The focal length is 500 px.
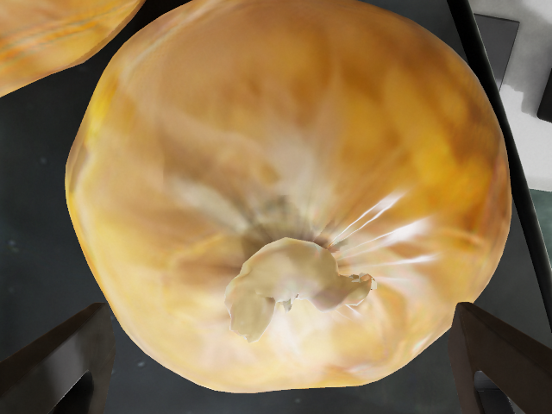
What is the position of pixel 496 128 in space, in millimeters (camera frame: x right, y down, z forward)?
(70, -25, 161)

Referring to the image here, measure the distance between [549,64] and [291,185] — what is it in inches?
42.94

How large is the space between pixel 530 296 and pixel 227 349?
188 mm

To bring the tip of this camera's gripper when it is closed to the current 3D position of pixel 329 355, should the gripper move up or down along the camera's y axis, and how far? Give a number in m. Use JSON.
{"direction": "down", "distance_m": 0.018}

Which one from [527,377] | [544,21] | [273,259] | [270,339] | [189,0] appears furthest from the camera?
[544,21]

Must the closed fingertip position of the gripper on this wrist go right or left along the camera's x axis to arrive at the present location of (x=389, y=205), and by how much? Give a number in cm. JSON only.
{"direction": "right", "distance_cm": 2.9}

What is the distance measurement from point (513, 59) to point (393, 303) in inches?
40.99

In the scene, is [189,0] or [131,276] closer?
[131,276]

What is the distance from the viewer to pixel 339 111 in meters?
0.14

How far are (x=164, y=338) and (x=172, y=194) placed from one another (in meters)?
0.05

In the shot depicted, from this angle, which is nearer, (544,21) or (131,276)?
(131,276)

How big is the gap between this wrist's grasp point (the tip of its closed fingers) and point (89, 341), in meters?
0.04

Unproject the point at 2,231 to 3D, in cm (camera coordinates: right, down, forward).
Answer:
(-13.6, 1.2, 25.0)

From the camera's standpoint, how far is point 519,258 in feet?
0.85

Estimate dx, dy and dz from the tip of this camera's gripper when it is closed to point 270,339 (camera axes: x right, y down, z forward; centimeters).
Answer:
(-0.3, 1.2, 3.1)

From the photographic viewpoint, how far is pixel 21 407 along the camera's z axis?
0.07 m

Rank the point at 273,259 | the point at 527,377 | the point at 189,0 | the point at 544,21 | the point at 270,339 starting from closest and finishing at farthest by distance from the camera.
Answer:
1. the point at 527,377
2. the point at 273,259
3. the point at 270,339
4. the point at 189,0
5. the point at 544,21

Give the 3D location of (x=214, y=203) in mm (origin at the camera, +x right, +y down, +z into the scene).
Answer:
(-17, -1, 136)

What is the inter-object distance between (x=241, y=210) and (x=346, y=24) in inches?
2.44

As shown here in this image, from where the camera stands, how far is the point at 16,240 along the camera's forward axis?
9.91 inches

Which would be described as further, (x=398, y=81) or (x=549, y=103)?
(x=549, y=103)

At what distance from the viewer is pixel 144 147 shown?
5.55 inches

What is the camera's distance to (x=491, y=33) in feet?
3.29

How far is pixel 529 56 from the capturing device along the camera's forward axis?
3.359 feet

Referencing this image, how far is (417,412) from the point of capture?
289mm

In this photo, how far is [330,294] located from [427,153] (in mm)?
49

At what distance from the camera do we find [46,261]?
0.839 feet
